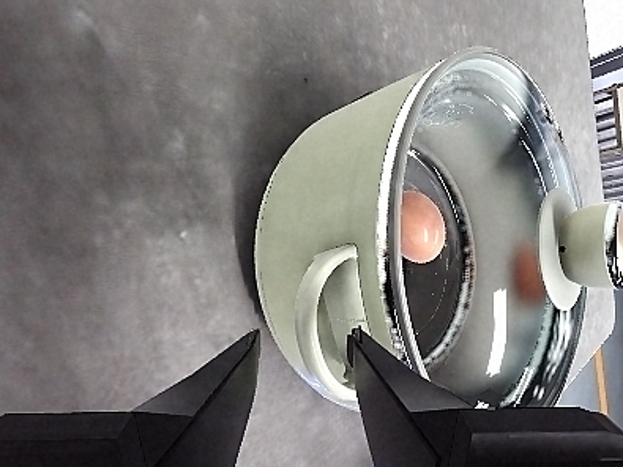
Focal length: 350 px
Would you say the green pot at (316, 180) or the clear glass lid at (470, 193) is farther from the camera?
The green pot.
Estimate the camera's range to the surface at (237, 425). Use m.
0.097 m.
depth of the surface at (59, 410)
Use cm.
18.3 cm.
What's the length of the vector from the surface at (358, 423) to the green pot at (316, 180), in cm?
23.2 cm.
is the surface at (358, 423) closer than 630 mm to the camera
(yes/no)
Yes.
